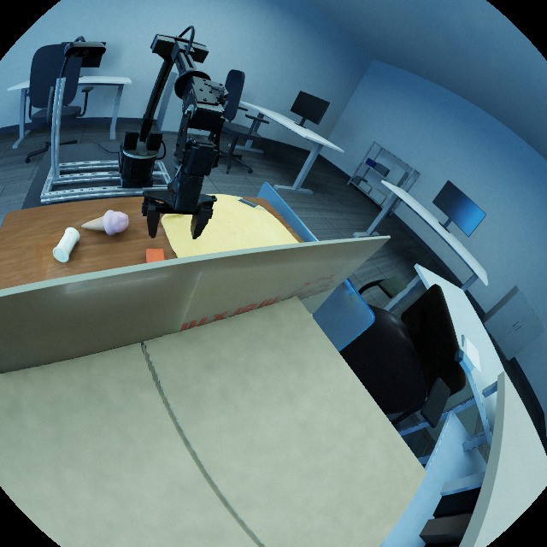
Q: the white spool at (60,251) further from lens than the cardboard panel at (144,301)
Return a boolean.
A: true
Q: Estimate how far the white spool at (60,251) lies from the cardboard panel at (144,301) in the physical scene. Measure in centimetres.
A: 22.9 cm
Q: Is it more than 200 cm from the camera to the surface at (451,300)? Return a boolean.
A: false
